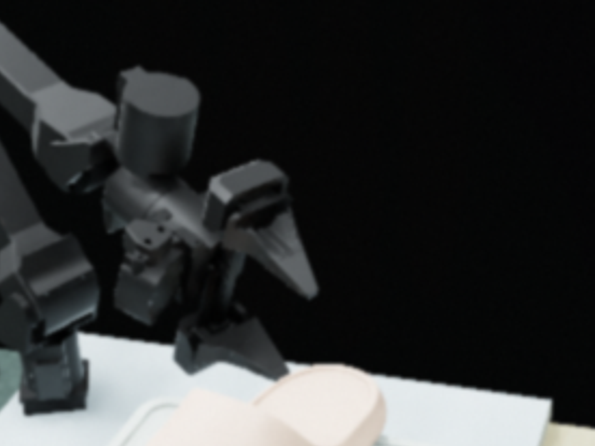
Tell me the distance between the camera and the spot at (132, 201). Reply in plain English.
The spot at (132, 201) has a depth from the camera of 109 centimetres.
what depth is the spot at (78, 421) at
Reply in plain English.
Relative to the camera, the spot at (78, 421) sits at a depth of 131 centimetres.
Between the spot at (162, 442) and the spot at (253, 235), which is further from where the shot was taken? Reply in plain English.
Between the spot at (162, 442) and the spot at (253, 235), the one that lies farther from the camera is the spot at (253, 235).
From this vantage point, how far off is the spot at (132, 244)? Reply in plain English.
The distance between the lens and the spot at (132, 244) is 102 centimetres.
Am I right that the spot at (147, 354) is closer to the camera than the spot at (177, 100), or not? True or false?
False.
Distance, the spot at (132, 201) to the spot at (147, 354)? Reply in plain English.
The actual distance between the spot at (132, 201) and the spot at (147, 354) is close to 36 centimetres.
Measure the straight-line distance from the spot at (253, 235) to the spot at (78, 421). Reply in plain English.
Between the spot at (253, 235) and the spot at (78, 421), the distance is 40 centimetres.
